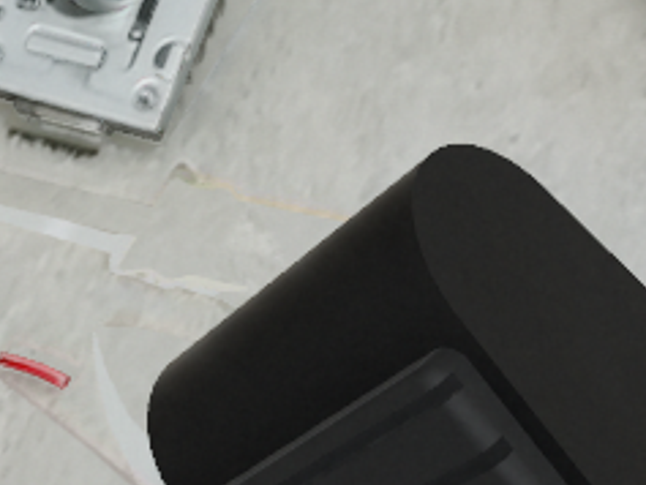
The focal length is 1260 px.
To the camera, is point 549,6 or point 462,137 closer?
point 462,137

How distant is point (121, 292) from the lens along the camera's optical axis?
343 millimetres

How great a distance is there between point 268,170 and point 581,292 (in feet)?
1.017

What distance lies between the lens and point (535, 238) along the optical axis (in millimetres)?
61

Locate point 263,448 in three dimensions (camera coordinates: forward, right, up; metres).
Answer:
(0.063, -0.003, -0.010)

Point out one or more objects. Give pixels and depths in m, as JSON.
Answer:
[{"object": "silver door lock", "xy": [72, 4], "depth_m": 0.376}]

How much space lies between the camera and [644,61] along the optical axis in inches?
15.61

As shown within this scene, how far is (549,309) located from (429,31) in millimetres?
351

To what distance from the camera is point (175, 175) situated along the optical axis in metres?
0.367

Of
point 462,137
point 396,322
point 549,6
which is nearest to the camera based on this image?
point 396,322

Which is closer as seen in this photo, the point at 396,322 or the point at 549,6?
the point at 396,322

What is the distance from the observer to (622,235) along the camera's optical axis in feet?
1.173

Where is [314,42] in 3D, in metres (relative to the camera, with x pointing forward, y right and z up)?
(0.399, -0.003, 0.063)

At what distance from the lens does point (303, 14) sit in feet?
1.330

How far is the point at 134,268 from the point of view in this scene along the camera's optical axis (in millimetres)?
348

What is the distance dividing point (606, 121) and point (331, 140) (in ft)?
0.273

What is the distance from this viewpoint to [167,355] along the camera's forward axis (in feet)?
1.090
